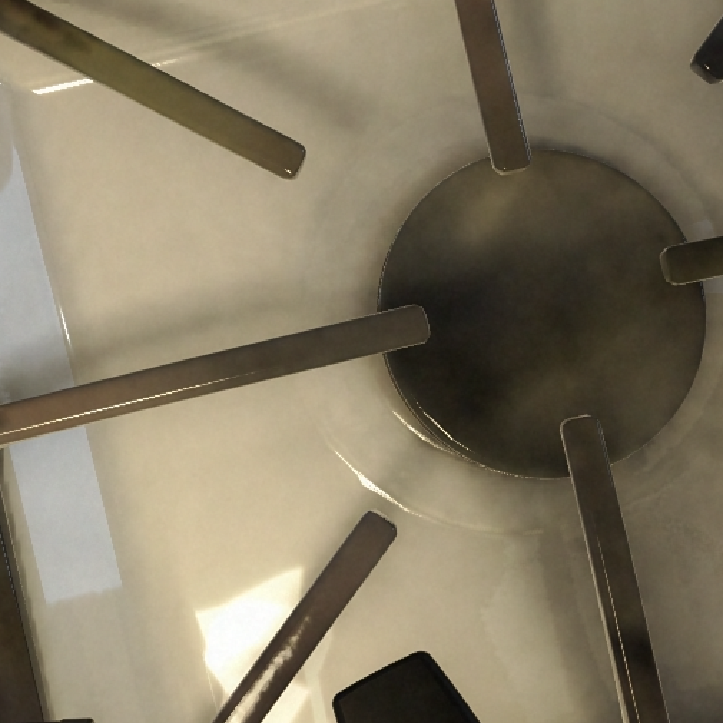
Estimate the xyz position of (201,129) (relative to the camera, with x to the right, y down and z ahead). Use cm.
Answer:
(-2.9, -4.1, 23.1)

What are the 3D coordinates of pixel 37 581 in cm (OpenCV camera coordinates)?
(-6.6, 4.5, 26.4)

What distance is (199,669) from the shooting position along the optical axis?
0.930 ft

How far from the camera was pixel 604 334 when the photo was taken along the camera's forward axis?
260 mm

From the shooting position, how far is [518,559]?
28.2 cm

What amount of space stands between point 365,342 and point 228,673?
0.095 m

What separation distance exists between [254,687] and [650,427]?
9.5 cm

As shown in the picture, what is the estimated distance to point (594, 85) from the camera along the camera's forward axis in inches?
11.25

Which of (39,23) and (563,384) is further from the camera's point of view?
(563,384)

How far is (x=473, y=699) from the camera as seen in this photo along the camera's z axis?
11.09 inches

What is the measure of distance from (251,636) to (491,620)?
5.3cm

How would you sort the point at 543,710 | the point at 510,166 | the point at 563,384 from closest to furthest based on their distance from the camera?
the point at 510,166
the point at 563,384
the point at 543,710

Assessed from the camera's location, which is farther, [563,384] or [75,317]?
[75,317]

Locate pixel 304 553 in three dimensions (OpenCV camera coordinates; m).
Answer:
(-0.013, 0.042, 0.284)

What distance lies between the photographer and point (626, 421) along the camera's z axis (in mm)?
260

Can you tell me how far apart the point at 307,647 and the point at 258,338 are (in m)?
0.082

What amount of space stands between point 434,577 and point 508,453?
0.039 m

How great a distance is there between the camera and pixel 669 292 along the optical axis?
261mm

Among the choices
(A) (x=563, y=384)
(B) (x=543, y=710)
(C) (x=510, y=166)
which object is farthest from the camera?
(B) (x=543, y=710)

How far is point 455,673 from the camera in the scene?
11.10 inches

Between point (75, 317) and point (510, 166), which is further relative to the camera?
point (75, 317)

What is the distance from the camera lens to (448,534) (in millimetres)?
283

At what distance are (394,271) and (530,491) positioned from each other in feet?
0.185
